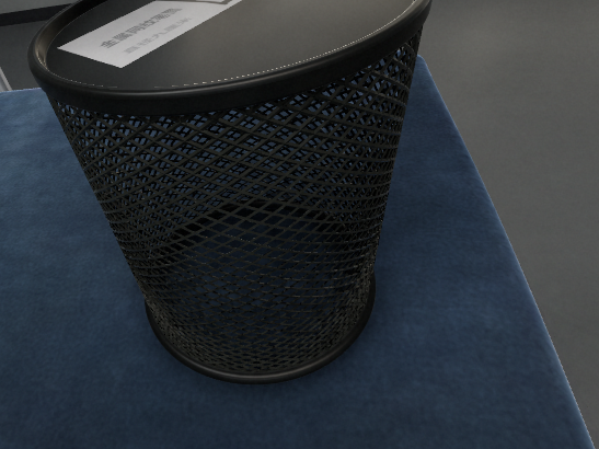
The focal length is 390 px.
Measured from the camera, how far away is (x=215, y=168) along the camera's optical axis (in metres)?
0.065

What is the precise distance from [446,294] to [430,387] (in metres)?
0.036

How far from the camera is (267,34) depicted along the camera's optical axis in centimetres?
7.4

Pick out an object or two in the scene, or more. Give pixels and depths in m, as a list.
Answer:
- mesh holder [358, 1]: 0.082 m

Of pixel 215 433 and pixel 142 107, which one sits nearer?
pixel 142 107

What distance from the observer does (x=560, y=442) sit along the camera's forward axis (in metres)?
0.116

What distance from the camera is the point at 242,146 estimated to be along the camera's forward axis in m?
0.063

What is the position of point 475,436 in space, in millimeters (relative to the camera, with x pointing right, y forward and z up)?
(46, 115, -59)

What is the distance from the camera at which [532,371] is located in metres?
0.130

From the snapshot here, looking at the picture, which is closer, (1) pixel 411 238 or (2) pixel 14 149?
(1) pixel 411 238

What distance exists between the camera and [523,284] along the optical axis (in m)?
0.155

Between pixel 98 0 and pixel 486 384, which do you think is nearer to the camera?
pixel 98 0

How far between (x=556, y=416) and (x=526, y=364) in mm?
15

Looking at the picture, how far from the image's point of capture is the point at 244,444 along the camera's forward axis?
10.8 cm

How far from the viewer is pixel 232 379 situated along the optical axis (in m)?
0.117

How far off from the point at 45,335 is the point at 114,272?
0.121 feet

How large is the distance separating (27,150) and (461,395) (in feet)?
0.860

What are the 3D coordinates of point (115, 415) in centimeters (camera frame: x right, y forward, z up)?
(-5.9, 11.1, -6.2)
